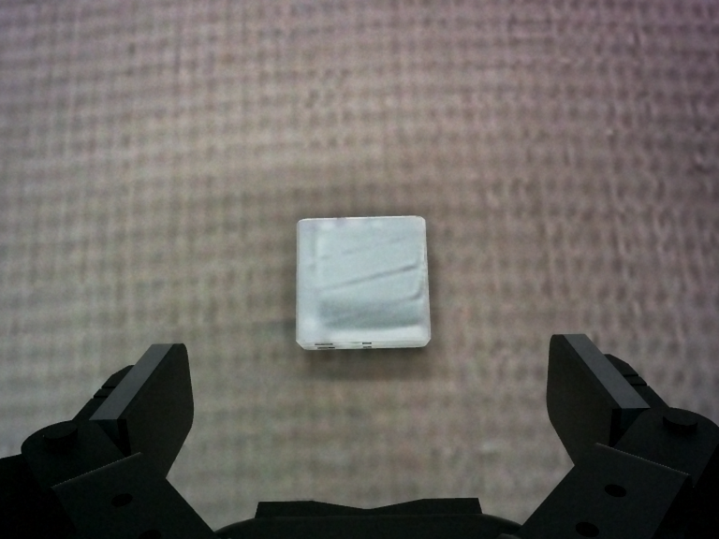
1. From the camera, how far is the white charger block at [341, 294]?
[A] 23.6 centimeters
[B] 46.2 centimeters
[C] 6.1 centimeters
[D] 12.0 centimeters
A
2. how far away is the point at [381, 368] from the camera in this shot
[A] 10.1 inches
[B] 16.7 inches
A
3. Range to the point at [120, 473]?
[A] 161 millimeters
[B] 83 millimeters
B
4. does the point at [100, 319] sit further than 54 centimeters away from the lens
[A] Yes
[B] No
B
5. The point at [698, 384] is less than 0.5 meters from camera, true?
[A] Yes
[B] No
A
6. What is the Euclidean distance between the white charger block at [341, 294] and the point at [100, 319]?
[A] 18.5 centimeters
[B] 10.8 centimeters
B
